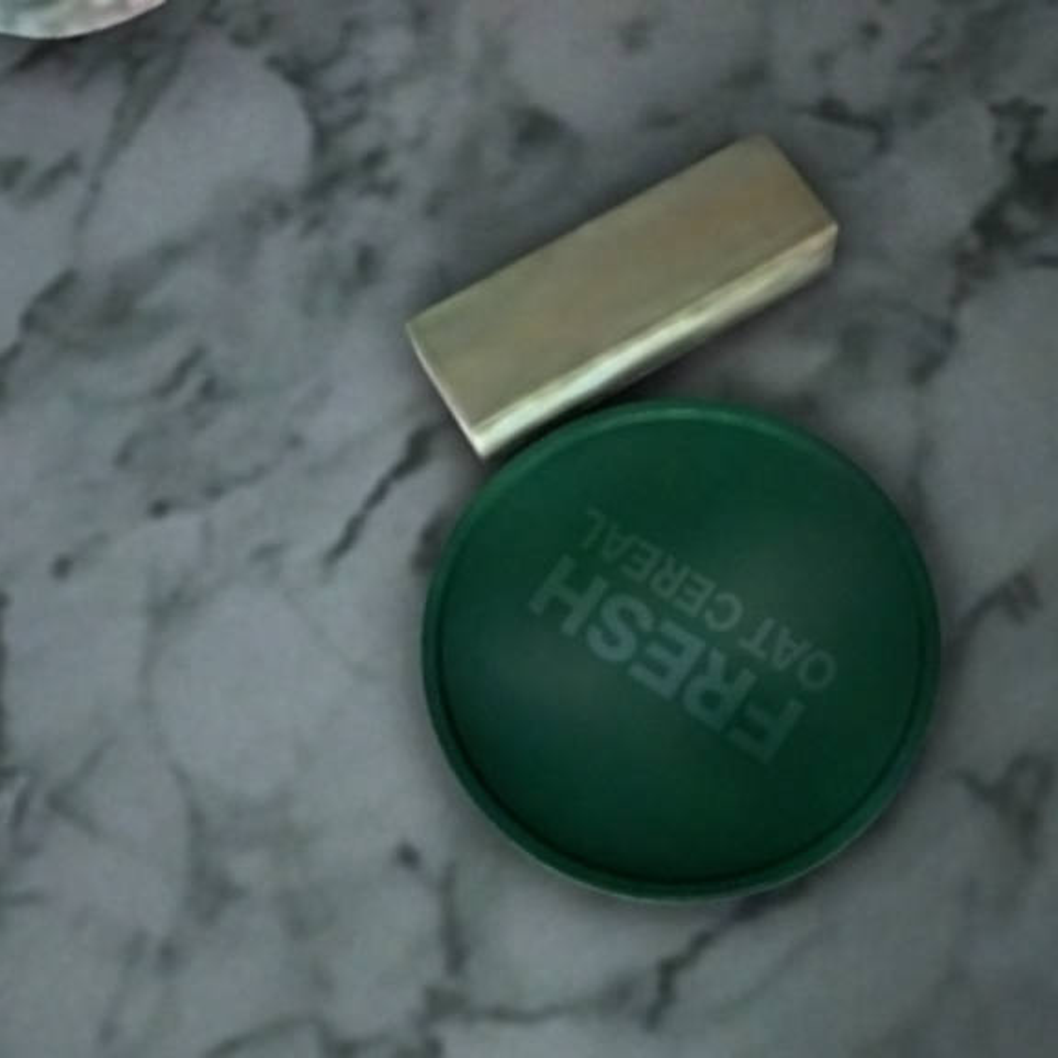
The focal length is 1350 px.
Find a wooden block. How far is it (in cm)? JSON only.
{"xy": [737, 250], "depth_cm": 23.4}
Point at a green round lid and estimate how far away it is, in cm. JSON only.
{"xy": [693, 752], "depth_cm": 21.4}
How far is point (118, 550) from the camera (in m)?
0.238
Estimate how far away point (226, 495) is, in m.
0.241
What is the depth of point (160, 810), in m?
0.221
